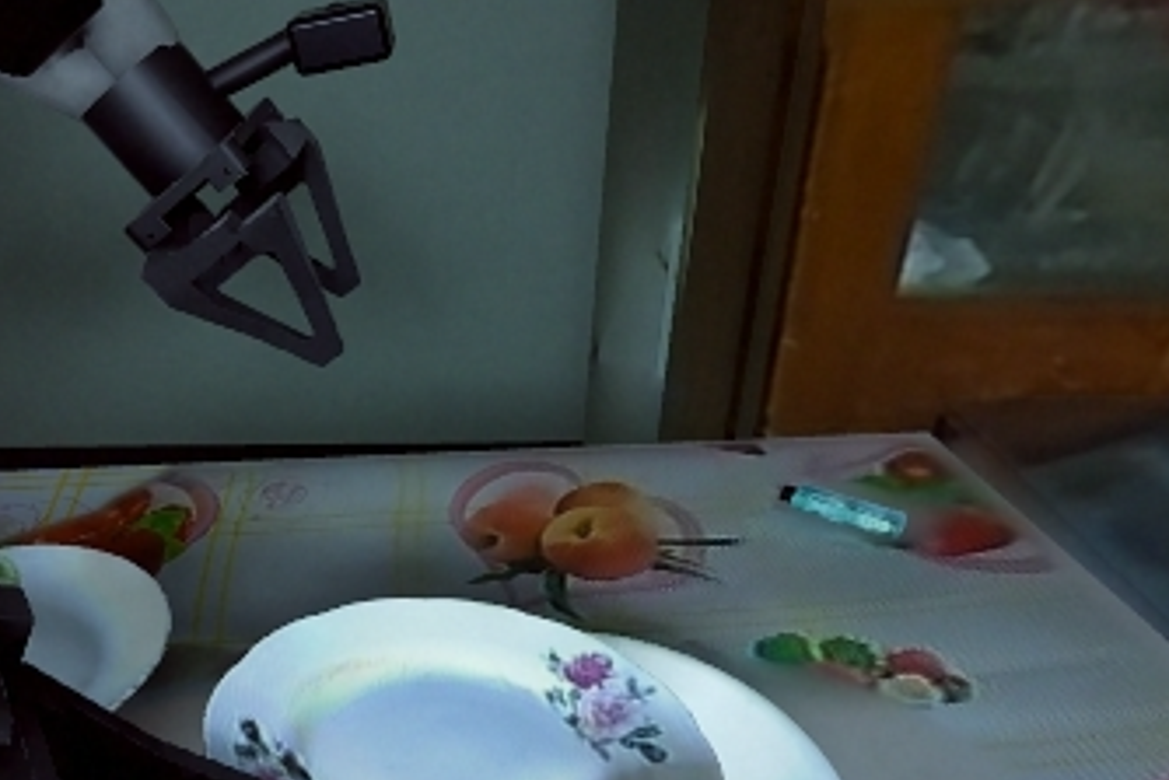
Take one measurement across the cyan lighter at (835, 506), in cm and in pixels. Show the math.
Physical size ≈ 7.5 cm
Endpoints: (780, 490), (902, 527)
Apparent size = √((902 − 780)² + (527 − 490)²) = 127 px
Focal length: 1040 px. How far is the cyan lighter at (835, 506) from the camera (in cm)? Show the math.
Depth = focal length × physical size / apparent size = 1040 × 7.5 / 127 = 61.4 cm
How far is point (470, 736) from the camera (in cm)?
35.4
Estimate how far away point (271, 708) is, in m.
0.335
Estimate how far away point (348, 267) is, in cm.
55.2
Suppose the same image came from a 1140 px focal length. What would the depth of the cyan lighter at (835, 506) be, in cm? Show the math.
Depth = focal length × physical size / apparent size = 1140 × 7.5 / 127 = 67.3 cm
